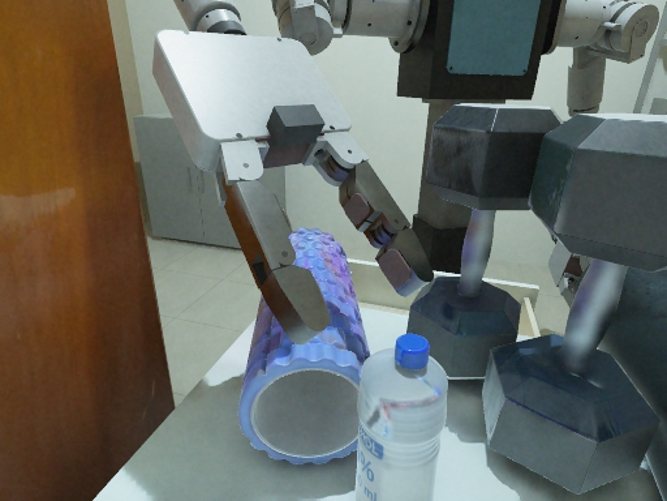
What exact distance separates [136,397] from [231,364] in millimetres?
241

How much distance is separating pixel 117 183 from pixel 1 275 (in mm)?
188

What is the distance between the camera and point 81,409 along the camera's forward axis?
543mm

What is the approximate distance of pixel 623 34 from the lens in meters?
0.946

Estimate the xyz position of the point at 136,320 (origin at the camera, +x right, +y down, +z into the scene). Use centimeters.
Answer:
(-31.4, 11.1, 62.4)

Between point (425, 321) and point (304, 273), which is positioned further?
point (425, 321)

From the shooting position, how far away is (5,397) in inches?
17.30

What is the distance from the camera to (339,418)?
1.363 ft

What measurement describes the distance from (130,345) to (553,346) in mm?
591

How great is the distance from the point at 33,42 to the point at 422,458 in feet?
1.810

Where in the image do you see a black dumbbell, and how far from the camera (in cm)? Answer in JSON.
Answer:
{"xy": [539, 422], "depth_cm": 35.1}

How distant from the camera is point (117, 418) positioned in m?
0.614

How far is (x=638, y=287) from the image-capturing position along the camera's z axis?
0.512 m

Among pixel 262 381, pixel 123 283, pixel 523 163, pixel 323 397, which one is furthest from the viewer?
pixel 123 283

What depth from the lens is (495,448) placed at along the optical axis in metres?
0.387

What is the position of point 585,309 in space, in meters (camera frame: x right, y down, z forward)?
(0.224, 0.053, 0.348)

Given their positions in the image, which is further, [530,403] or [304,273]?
[530,403]

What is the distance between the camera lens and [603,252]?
0.958 ft

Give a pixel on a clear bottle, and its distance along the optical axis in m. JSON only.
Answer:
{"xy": [383, 407], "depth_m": 0.274}
